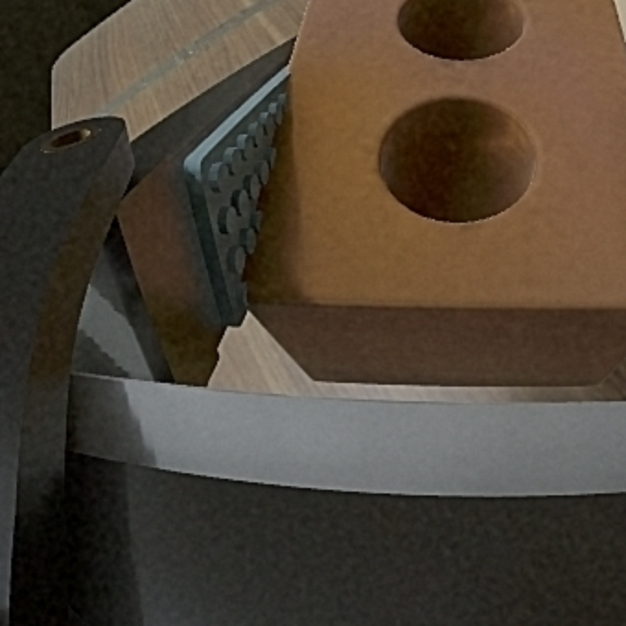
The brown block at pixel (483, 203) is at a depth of 0.096 m.
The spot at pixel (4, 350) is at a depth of 0.024 m.
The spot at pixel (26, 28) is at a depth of 1.517 m.
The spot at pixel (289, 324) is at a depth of 0.075 m.
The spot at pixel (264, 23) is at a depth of 0.418 m.
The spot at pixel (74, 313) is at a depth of 0.032 m.
